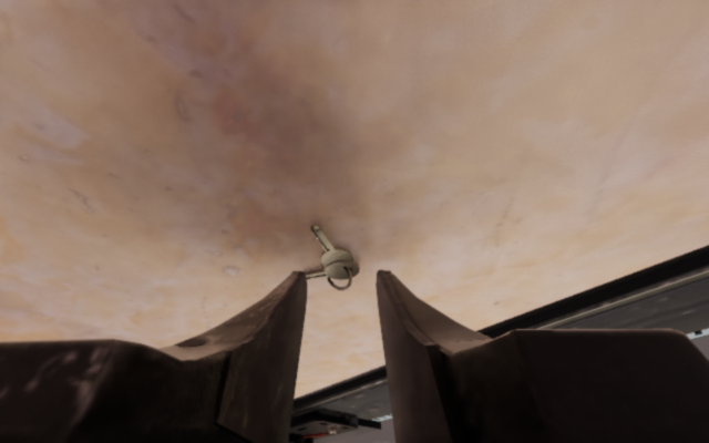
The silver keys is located 11 mm from the end effector's fingertips.
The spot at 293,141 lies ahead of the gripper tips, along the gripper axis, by 12 mm.
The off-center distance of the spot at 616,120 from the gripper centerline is 94 mm to the right.
